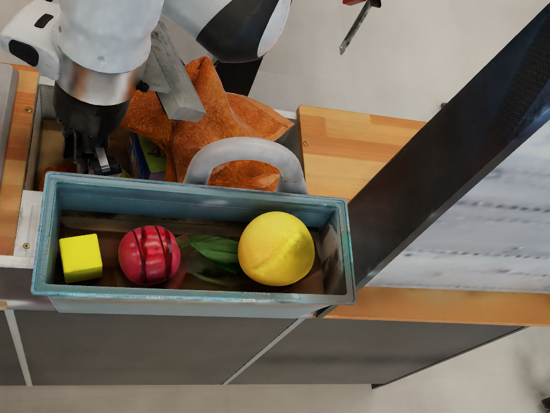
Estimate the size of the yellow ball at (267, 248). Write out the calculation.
Actual size ≈ 6.5 cm
Endpoints: (237, 248), (314, 248)
Apparent size = 314 - 237 = 77 px
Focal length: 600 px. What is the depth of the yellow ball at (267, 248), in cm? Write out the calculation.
Distance = focal length · actual size / apparent size = 600 · 6.5 / 77 = 50.6 cm
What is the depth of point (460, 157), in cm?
44.1
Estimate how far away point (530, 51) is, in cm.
37.8
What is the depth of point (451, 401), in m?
1.337
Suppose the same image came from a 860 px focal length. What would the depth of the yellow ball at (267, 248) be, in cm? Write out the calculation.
Distance = focal length · actual size / apparent size = 860 · 6.5 / 77 = 72.6 cm
